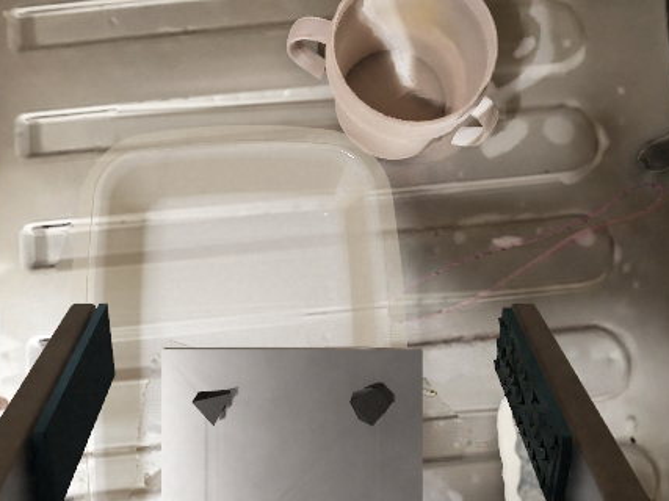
### camera to the beige-pink cup located at (398,90) distance pls
Roughly 48.0 cm

### Give me the depth of the point at (480,82).
Roughly 41.5 cm

### What's the depth to the point at (593,432)?
Roughly 15.4 cm

